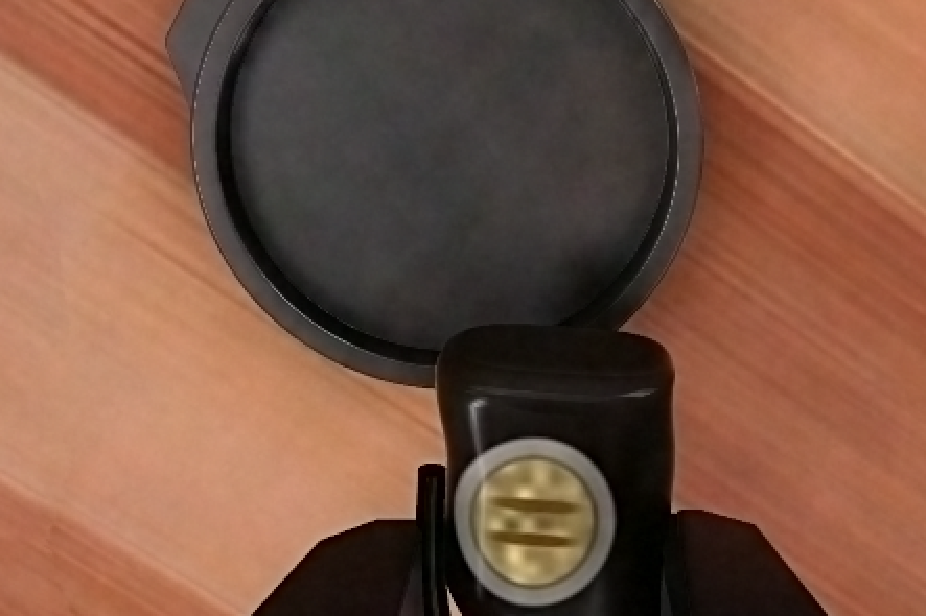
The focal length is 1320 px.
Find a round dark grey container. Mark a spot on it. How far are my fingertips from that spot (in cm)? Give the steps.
Where the fingertips would meet: at (540, 603), depth ≈ 16.4 cm
Round dark grey container: at (337, 72), depth ≈ 17.2 cm
Forward = object depth - fingertip depth = 17.2 - 16.4 = 0.8 cm
Right of the fingertips ≈ -2.7 cm
Down from the fingertips ≈ -6.7 cm
Total distance = √(forward² + right² + down²) = √(0.8² + (-2.7)² + (-6.7)²) = 7.3 cm
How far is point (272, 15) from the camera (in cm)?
17.1
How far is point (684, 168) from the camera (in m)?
0.171
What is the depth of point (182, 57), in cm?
16.9
